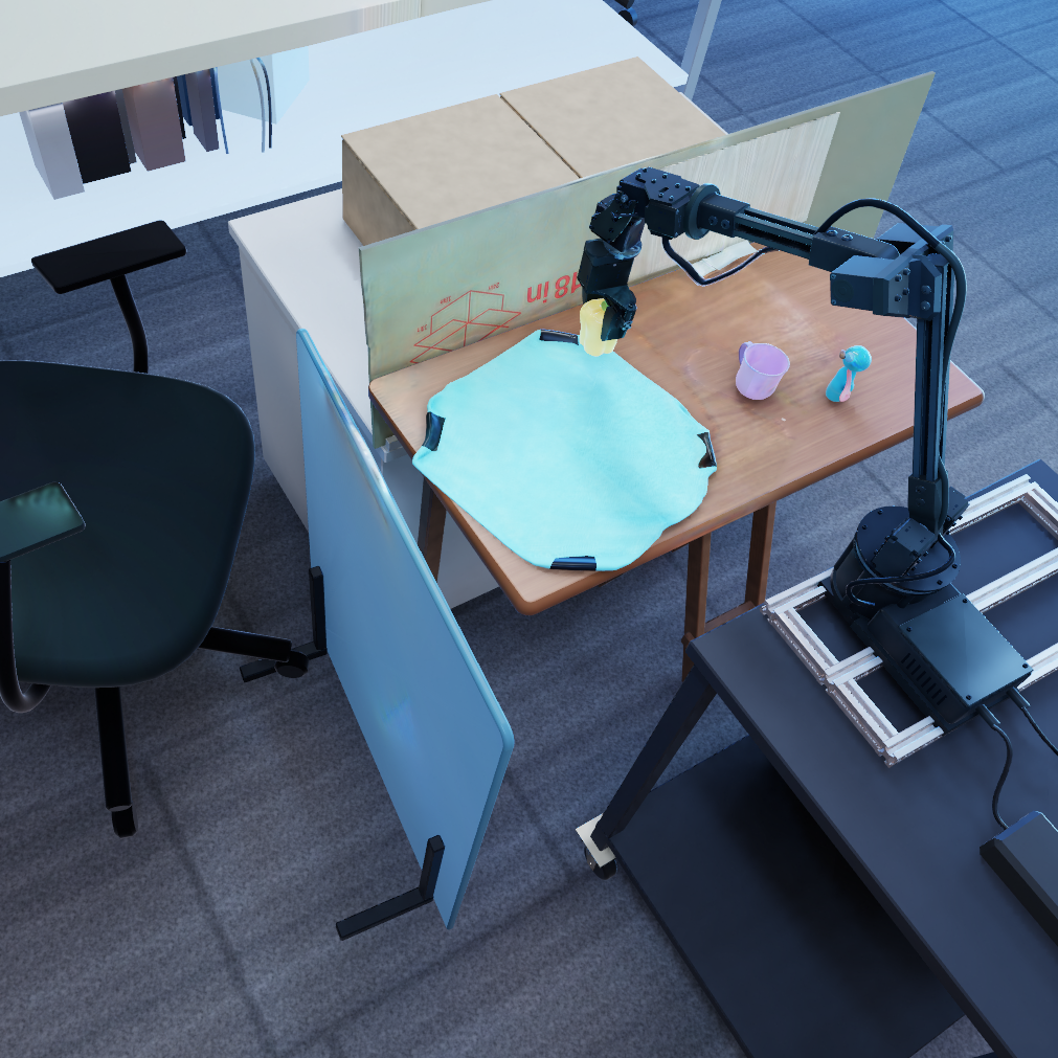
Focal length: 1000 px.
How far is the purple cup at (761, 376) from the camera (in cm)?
116.1
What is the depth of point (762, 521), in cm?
159.2
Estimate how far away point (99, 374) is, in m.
1.449
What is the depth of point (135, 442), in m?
1.384
